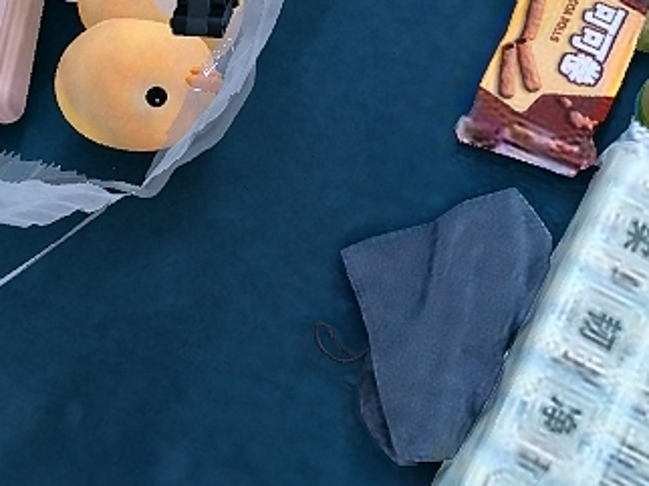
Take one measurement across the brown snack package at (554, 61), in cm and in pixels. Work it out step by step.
Real size ≈ 8.7 cm
Edge pixels: (500, 42), (620, 85)
Size in the image = √((620 - 500)² + (85 - 42)²) = 127 px
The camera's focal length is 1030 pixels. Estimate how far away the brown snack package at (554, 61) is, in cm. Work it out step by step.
Distance = focal length · real size / size in the image = 1030 · 8.7 / 127 = 70.6 cm
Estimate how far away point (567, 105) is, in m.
0.705
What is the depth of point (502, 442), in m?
0.610
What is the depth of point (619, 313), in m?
0.631
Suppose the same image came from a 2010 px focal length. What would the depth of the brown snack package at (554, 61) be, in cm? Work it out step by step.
Distance = focal length · real size / size in the image = 2010 · 8.7 / 127 = 137.7 cm
